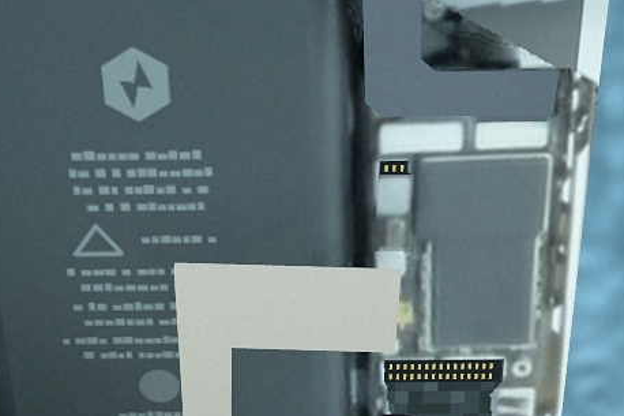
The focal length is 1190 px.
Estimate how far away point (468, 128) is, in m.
0.120
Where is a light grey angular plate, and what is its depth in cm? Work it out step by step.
Location: (202, 304)
Endpoints: (178, 349), (395, 349)
Size in pixels = 395 - 178 = 217 px
True size: about 1.9 cm
Distance from the camera = focal length * true size / size in pixels = 1190 * 1.9 / 217 = 10.4 cm
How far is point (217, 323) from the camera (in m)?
0.103
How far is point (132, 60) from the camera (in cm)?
11.6
